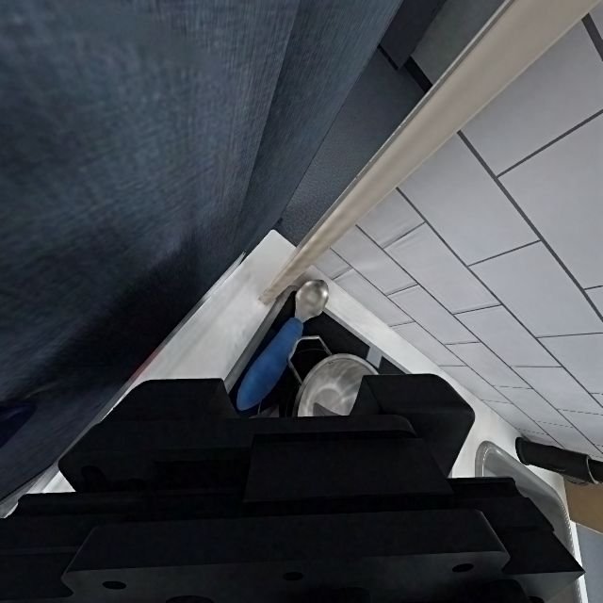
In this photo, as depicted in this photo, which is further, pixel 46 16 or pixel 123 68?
pixel 123 68

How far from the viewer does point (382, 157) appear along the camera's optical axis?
0.06m

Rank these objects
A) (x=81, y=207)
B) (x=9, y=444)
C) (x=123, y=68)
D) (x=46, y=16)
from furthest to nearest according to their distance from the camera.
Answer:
(x=9, y=444) > (x=81, y=207) > (x=123, y=68) > (x=46, y=16)

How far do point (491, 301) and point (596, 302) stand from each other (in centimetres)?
4.9

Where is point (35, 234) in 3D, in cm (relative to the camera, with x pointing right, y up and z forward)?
(-13.7, 3.5, 10.2)

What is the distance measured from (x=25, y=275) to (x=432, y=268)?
267 millimetres

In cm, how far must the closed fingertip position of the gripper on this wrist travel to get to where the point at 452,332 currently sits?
18.2

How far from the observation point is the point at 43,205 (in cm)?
9.8

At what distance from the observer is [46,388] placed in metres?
0.20

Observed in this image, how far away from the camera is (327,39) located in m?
0.24

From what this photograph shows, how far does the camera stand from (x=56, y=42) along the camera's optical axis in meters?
0.07

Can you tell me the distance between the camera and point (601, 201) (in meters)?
0.09

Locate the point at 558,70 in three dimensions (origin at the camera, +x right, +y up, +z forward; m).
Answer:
(0.096, 0.086, 0.074)

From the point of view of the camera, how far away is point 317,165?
4.208ft

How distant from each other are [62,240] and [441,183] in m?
0.23

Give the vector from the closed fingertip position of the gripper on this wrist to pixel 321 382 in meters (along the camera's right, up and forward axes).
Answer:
(0.022, 0.004, 0.036)

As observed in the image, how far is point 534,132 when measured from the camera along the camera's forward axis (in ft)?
0.29

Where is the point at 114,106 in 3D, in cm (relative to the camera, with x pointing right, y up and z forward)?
(-9.1, 9.5, 9.7)

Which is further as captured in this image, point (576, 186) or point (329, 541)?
point (576, 186)

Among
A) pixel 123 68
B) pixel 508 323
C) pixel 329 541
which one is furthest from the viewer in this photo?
pixel 508 323

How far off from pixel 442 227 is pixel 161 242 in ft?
0.84

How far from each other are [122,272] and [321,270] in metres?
0.20

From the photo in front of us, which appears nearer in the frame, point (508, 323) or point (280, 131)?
point (508, 323)

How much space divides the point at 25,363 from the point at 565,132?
1.159 feet

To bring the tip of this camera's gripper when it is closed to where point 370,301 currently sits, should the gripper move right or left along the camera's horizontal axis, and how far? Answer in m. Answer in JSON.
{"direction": "right", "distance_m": 0.085}

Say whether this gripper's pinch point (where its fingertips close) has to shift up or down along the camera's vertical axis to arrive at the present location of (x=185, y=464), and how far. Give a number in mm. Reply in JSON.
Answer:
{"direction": "up", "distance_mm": 49}

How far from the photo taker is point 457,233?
133 mm
